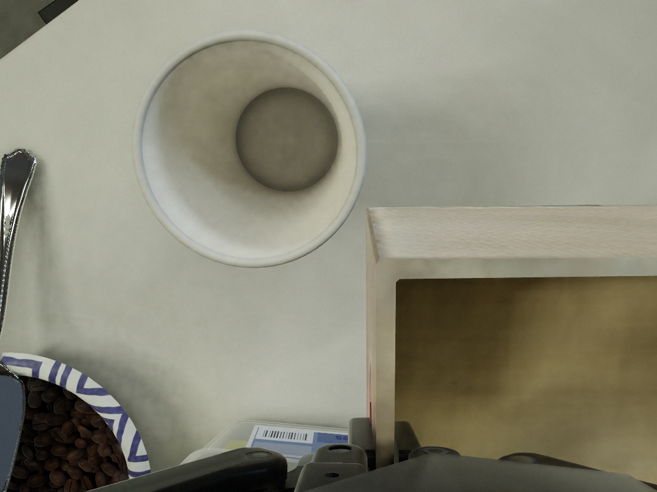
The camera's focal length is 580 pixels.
direct distance the paper cup at x=221, y=120–the point at x=202, y=333 (cm) = 13.8
farther from camera (the paper cup at x=221, y=120 vs the point at x=498, y=219) = paper cup at x=221, y=120
shallower of the point at x=233, y=222 and the point at x=202, y=333 = point at x=233, y=222
the point at x=503, y=94 depth from viewpoint (cm) = 31.9
farther from lens, the point at x=39, y=344 or the point at x=343, y=67 = point at x=39, y=344
the point at x=451, y=120 depth from viewpoint (cm) = 32.4
d(the point at x=498, y=219, the point at x=233, y=222) (cm) = 13.4
